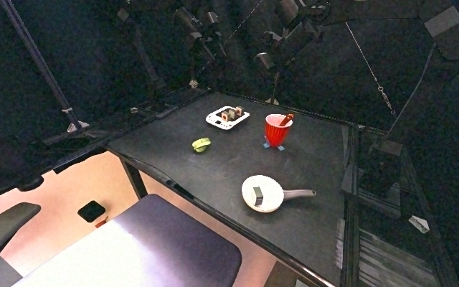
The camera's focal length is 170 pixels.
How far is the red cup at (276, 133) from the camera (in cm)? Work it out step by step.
Physical size ≈ 13.2 cm
Opposite edges: (274, 147), (280, 114)
Size in pixels = √((280 - 274)² + (147 - 114)²) = 34 px
Depth = focal length · physical size / size in pixels = 170 · 13.2 / 34 = 66.0 cm
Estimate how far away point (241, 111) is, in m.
0.809
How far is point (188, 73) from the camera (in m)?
1.191
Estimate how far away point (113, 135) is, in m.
0.692
